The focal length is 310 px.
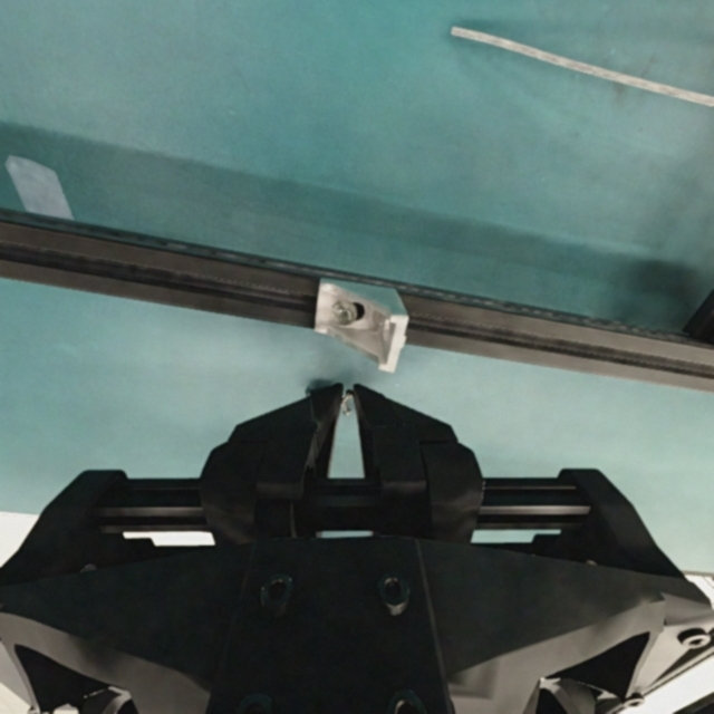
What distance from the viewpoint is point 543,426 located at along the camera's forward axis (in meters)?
0.19

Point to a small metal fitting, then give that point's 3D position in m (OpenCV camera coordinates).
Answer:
(378, 345), at (0.007, -0.004, 0.105)

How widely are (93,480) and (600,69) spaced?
0.631 ft

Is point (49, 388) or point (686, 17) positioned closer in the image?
point (686, 17)

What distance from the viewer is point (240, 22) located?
10.4cm

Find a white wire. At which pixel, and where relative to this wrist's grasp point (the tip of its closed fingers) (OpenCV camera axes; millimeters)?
(462,31), offset (40, -127, -61)

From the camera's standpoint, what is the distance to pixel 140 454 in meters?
0.19

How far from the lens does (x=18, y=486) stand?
205mm

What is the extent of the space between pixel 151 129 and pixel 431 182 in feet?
0.36

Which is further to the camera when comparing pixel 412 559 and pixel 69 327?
pixel 69 327

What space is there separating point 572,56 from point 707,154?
72mm

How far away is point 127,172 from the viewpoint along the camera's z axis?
0.12 m

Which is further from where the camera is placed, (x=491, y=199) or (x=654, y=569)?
(x=491, y=199)

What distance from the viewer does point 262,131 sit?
11.8cm

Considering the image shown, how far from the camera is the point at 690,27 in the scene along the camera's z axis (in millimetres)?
107

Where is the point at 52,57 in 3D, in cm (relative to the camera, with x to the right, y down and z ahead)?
(-10.6, -10.5, 10.7)

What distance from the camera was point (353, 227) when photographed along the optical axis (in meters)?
0.14

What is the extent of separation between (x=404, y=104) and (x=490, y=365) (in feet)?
0.41

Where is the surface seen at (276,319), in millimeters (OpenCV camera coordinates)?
(-30, -14, 114)
